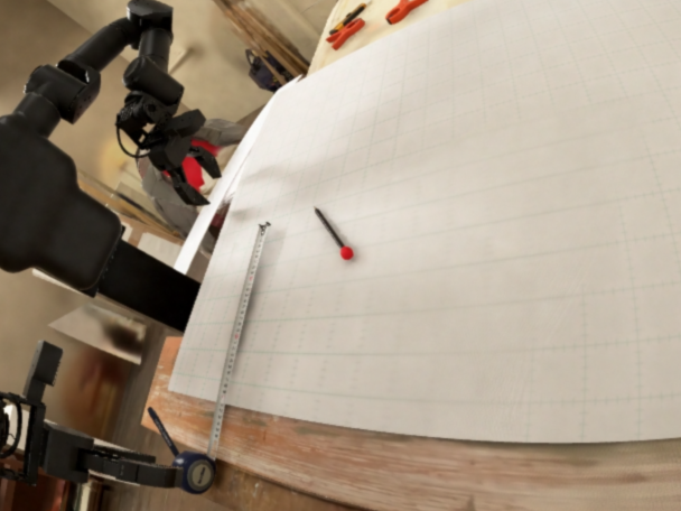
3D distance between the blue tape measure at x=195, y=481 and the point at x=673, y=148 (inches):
28.1
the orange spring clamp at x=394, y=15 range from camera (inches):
31.9
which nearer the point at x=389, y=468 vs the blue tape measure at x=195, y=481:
point at x=389, y=468
